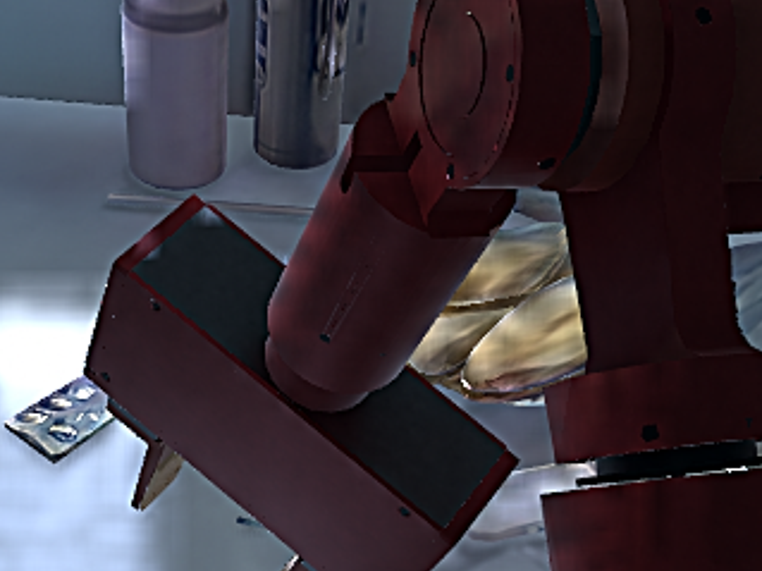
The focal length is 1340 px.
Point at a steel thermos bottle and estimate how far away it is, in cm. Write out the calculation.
Pixel: (295, 63)
Opposite edges: (258, 7), (348, 13)
Apparent size = √((348 − 258)² + (13 − 7)²) = 90 px
True size ≈ 6.6 cm
Distance from the camera = focal length × true size / apparent size = 1340 × 6.6 / 90 = 98.3 cm
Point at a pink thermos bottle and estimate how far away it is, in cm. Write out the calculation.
Pixel: (161, 149)
Opposite edges: (124, 62), (226, 62)
Apparent size = 226 − 124 = 102 px
True size ≈ 7.4 cm
Distance from the camera = focal length × true size / apparent size = 1340 × 7.4 / 102 = 97.2 cm
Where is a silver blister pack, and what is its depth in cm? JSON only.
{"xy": [56, 431], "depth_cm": 82.7}
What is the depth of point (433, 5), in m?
0.33
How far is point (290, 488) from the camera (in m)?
0.45
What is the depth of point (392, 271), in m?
0.35
